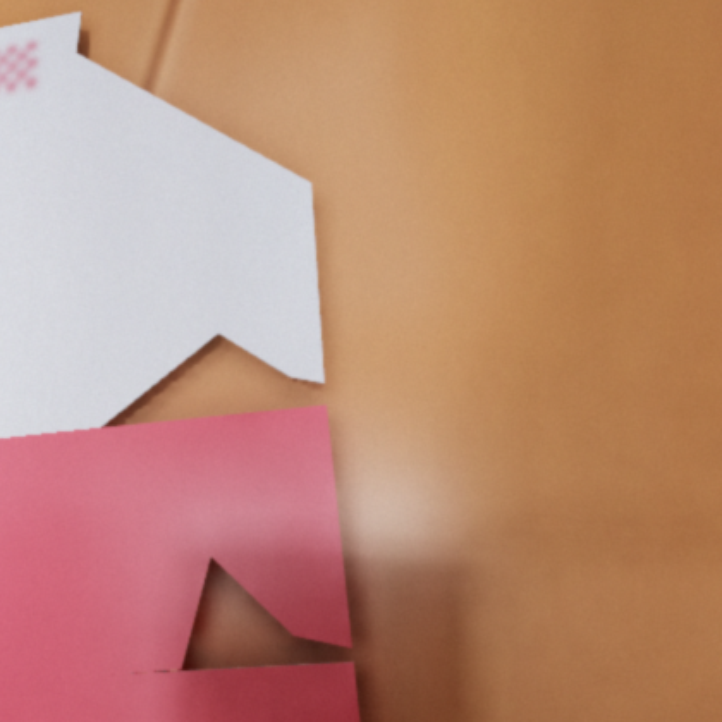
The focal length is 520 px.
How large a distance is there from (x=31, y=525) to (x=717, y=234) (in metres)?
0.182

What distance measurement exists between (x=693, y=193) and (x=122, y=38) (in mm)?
159

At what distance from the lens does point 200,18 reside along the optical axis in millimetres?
166

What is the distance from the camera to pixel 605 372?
14.3 centimetres

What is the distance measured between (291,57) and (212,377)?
9.3cm

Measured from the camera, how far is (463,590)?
123 mm

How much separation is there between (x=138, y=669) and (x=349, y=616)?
5.2cm

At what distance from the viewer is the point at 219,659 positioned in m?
0.110

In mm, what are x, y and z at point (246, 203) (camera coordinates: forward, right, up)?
(142, -32, 39)

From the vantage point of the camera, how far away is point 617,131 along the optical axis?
16.4cm

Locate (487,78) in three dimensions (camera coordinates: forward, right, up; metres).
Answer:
(0.166, 0.028, 0.070)

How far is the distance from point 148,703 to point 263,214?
12.4 centimetres

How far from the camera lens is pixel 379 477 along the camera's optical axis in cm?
12.9

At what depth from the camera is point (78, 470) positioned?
4.52 inches

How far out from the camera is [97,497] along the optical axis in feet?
0.371

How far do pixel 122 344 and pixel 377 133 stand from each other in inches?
3.48

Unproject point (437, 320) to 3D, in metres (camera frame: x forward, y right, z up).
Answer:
(0.143, 0.016, 0.008)

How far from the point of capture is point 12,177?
0.455 feet
